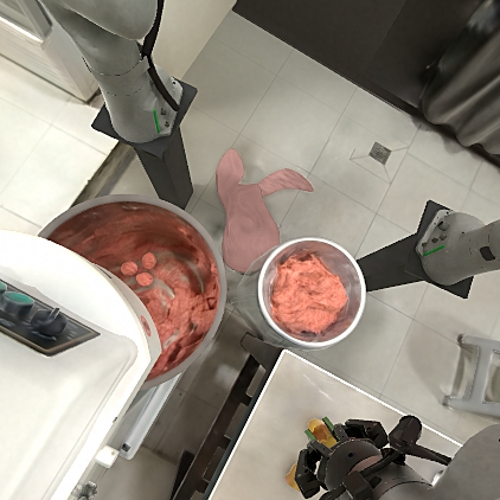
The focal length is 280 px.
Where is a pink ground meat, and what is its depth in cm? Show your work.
Pixel: (309, 290)
Edges: (312, 241), (312, 342)
Size in the image = 342 - 241 = 101 px
Physical size ~ 27.7 cm
Distance = focal length * physical size / size in the image = 280 * 27.7 / 101 = 76.8 cm
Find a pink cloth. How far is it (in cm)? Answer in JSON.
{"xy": [244, 232], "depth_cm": 133.7}
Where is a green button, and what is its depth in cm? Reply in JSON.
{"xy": [21, 306], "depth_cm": 30.5}
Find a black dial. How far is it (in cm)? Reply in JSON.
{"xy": [50, 318], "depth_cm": 30.1}
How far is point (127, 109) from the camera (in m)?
0.661
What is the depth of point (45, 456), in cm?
26.8
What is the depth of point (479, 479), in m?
0.189
